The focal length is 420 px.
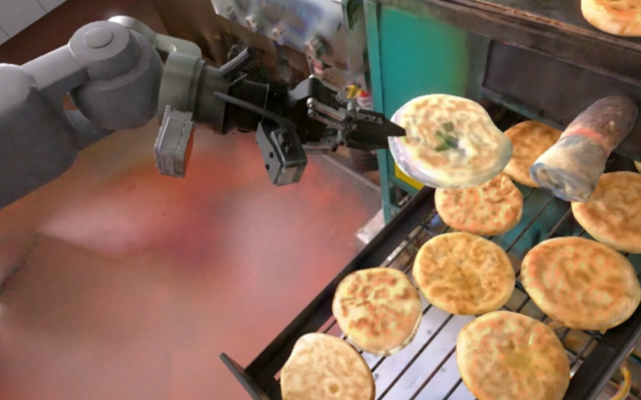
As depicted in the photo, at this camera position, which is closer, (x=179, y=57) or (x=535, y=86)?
(x=179, y=57)

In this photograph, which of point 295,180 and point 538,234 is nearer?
point 295,180

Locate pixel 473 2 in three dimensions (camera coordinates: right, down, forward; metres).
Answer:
(0.194, -0.255, 0.576)

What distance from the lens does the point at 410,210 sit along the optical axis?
0.66 m

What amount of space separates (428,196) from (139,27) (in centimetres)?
46.8

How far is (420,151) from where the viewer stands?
0.45 meters

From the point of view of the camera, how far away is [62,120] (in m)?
0.37

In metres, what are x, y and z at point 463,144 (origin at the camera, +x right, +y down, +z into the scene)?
(0.146, -0.057, 0.458)

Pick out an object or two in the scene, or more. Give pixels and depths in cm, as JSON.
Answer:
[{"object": "black oven rack", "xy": [275, 353], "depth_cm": 57.7}, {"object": "pale pie", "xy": [469, 159], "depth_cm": 44.9}, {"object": "golden pie", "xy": [463, 279], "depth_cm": 56.9}]

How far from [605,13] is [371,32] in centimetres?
33.7

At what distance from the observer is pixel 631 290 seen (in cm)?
53.1

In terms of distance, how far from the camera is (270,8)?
3.609ft

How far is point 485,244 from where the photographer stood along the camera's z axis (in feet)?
1.94

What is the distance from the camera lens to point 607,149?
1.646 feet

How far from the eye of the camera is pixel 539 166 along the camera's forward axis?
0.51 m

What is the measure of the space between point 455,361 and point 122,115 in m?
1.09

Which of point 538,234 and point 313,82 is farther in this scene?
point 538,234
